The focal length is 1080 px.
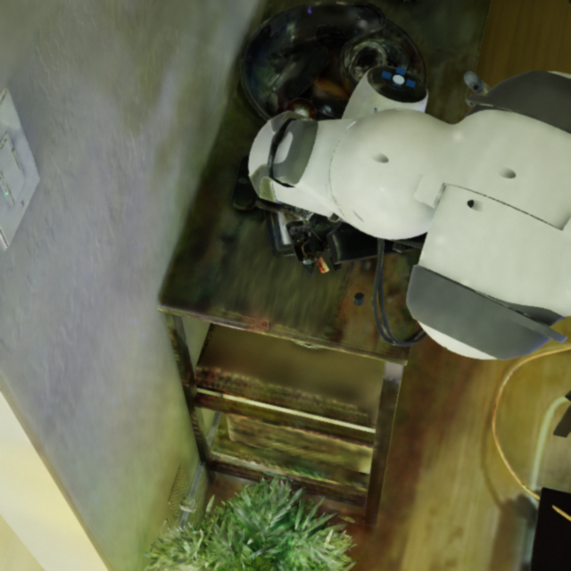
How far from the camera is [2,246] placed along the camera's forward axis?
920 mm

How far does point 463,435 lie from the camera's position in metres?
2.166

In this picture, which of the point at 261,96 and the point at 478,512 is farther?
the point at 478,512

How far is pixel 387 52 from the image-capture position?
64.86 inches

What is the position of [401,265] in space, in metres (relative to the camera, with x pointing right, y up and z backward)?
(0.159, 0.028, -1.488)

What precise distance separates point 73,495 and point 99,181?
389 millimetres

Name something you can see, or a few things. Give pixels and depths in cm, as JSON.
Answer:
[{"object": "small bushy plant", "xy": [224, 540], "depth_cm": 166.8}, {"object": "pale flat panel", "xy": [8, 163], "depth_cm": 88.4}]

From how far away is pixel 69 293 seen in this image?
111.0 cm

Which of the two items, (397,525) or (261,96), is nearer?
(261,96)

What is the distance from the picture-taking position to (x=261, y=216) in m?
1.533

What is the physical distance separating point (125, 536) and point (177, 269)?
401 millimetres

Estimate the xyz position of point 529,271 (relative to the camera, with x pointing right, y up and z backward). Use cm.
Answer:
(17.0, 1.0, -75.3)

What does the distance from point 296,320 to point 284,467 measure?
636 mm

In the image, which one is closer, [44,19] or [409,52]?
[44,19]

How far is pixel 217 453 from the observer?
2.032 meters

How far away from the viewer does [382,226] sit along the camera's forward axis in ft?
2.787

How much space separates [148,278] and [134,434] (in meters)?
0.237

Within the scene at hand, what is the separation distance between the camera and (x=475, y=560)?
80.31 inches
